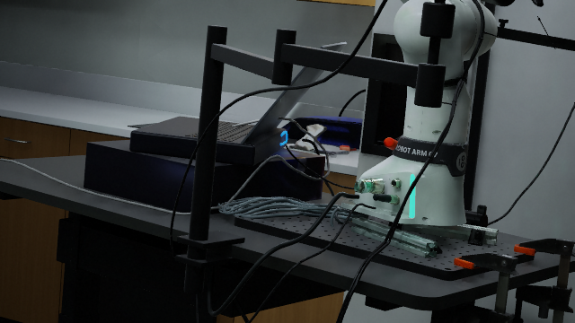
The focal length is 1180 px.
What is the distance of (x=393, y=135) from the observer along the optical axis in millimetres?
3442

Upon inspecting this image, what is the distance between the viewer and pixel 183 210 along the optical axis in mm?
2185

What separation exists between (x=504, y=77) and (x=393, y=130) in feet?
1.201

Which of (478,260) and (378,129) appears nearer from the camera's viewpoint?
(478,260)

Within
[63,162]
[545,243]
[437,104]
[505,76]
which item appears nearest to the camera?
[437,104]

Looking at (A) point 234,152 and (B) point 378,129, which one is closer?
(A) point 234,152

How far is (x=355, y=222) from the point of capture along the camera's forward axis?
6.829 feet

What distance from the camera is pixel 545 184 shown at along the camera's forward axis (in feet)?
10.631

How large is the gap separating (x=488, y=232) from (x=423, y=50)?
0.380m

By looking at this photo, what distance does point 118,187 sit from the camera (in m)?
2.283

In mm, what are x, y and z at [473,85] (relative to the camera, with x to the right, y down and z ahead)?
(526, -215, 3346)

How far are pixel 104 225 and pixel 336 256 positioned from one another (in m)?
0.615

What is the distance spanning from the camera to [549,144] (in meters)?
3.226

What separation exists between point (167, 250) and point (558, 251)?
2.345 feet

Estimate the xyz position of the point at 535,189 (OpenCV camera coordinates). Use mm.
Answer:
(683, 78, 3256)

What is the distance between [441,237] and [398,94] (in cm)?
134.4

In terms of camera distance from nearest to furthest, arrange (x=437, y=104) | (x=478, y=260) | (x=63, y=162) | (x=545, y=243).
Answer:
1. (x=437, y=104)
2. (x=478, y=260)
3. (x=545, y=243)
4. (x=63, y=162)

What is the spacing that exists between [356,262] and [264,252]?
0.493 ft

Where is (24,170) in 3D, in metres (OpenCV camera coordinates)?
(-0.553, 0.018, 2.482)

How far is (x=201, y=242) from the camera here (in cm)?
190.7

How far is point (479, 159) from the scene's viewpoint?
3325 mm

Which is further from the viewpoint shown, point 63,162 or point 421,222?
point 63,162

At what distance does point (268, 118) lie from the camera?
226.7cm
